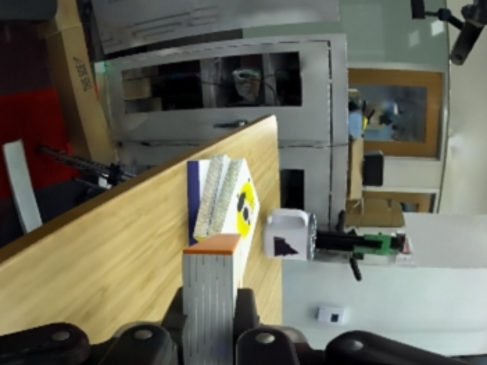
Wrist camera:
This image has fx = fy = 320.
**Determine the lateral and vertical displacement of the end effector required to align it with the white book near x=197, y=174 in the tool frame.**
28 millimeters to the left, 54 millimeters up

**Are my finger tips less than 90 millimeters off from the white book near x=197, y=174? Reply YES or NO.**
NO

